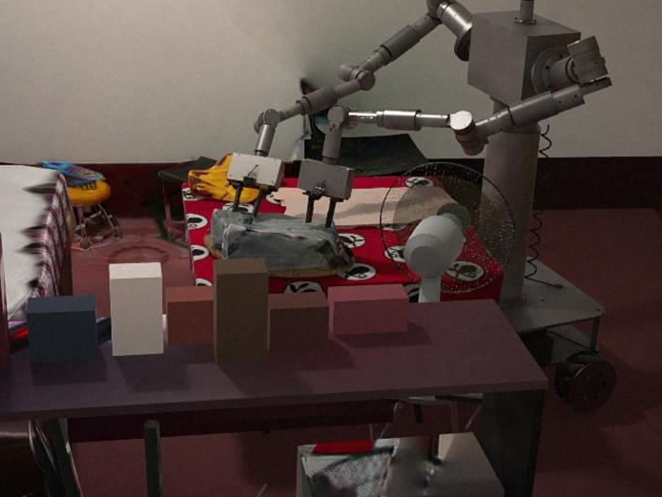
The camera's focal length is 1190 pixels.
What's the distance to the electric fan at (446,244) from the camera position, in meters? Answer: 2.79 m, roughly.
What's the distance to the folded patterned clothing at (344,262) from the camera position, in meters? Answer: 3.29 m, roughly.
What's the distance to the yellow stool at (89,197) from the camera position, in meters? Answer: 4.65 m, roughly.
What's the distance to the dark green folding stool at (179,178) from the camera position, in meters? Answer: 4.64 m, roughly.
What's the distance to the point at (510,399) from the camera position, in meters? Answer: 2.52 m, roughly.
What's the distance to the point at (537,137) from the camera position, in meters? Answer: 3.53 m, roughly.
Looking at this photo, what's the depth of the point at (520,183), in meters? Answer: Estimated at 3.55 m.
